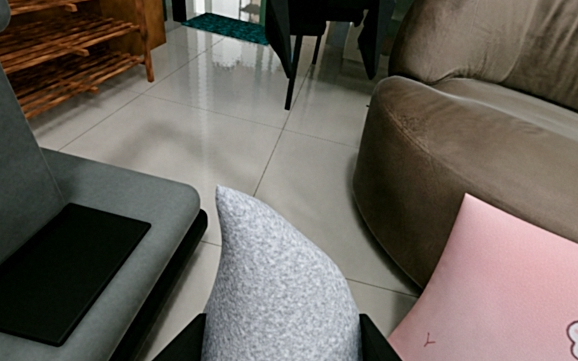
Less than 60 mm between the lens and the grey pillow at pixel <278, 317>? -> No.
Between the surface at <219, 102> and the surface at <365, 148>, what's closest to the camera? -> surface at <365, 148>
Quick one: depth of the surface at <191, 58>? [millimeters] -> 1567
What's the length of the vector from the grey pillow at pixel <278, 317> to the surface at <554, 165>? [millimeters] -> 558
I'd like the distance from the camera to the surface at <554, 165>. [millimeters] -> 445
